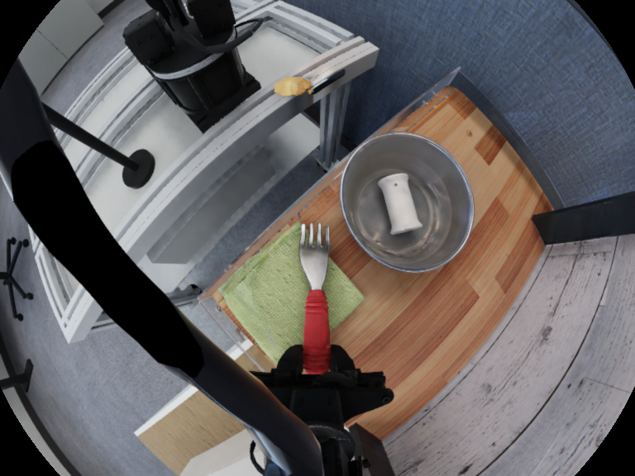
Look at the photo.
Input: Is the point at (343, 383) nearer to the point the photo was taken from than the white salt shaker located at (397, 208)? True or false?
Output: True
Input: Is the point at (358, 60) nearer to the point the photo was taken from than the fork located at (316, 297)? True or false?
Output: False
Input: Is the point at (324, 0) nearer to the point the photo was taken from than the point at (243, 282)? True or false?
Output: False
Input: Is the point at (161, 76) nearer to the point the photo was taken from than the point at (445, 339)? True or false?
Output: True
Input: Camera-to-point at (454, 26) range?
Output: 21.0 centimeters
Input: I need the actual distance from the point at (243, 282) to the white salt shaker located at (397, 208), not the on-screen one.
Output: 15.4 centimeters
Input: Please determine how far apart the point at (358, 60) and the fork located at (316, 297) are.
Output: 30.0 centimeters
